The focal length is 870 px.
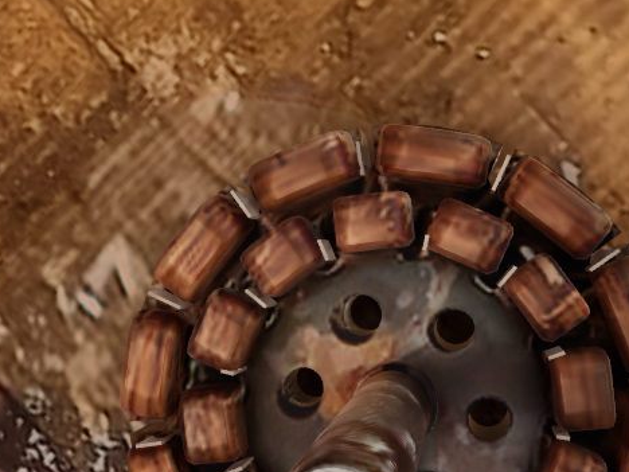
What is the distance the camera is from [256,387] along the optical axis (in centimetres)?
20.5

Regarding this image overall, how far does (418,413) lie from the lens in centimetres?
16.4

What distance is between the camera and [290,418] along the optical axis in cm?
20.4

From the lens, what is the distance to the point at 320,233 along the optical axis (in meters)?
0.20

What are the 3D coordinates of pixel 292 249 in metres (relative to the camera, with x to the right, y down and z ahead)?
(-0.005, 0.003, 0.193)

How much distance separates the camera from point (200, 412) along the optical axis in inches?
7.70

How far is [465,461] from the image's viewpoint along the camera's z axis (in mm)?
196

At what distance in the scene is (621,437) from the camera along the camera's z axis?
0.19m

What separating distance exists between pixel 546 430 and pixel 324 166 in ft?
0.26

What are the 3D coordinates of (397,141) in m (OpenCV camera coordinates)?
(0.018, -0.021, 0.192)

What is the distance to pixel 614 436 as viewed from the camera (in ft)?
0.62

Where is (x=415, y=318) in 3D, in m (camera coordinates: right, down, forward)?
(0.024, 0.019, 0.199)

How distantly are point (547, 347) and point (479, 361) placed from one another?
0.02m

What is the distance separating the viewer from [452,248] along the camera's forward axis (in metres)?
0.19

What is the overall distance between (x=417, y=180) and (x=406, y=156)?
10mm
